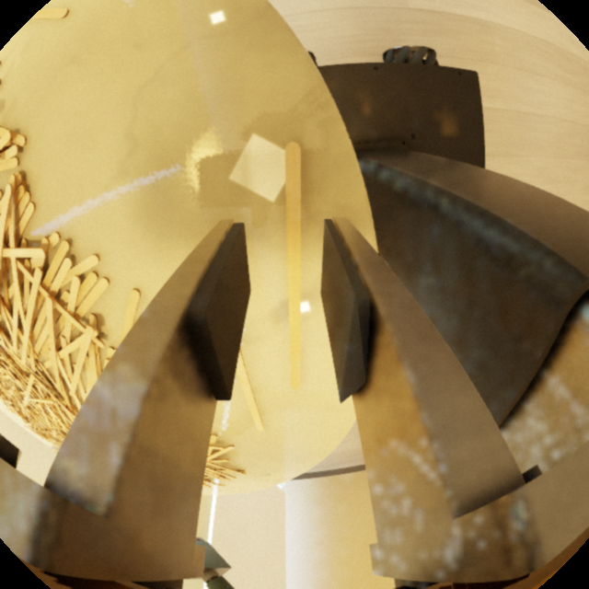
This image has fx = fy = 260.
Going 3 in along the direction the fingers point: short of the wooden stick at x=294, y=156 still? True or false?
false

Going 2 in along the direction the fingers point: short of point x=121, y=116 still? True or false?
false

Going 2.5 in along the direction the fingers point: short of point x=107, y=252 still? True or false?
false

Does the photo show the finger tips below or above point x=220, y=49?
below

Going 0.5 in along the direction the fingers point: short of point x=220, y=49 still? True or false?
true

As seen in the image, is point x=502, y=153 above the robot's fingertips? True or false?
true

